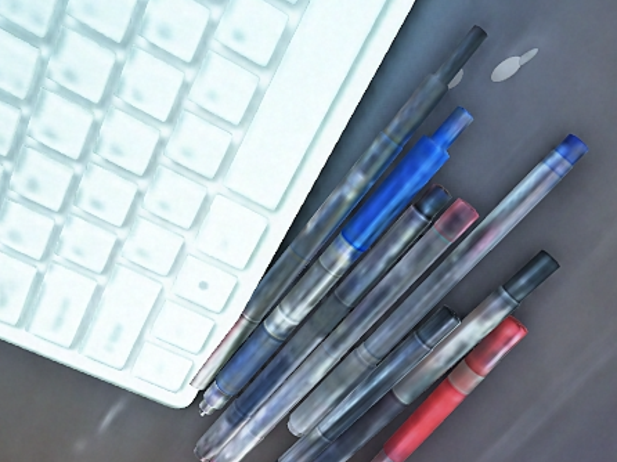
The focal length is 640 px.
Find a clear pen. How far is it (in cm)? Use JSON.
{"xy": [367, 364], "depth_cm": 22.6}
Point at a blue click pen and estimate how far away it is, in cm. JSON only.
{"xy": [421, 170], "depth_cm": 19.7}
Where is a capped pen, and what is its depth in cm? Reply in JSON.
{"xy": [450, 320], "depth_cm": 21.7}
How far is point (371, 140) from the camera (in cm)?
20.5
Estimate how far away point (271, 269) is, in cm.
22.0
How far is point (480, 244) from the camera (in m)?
0.205
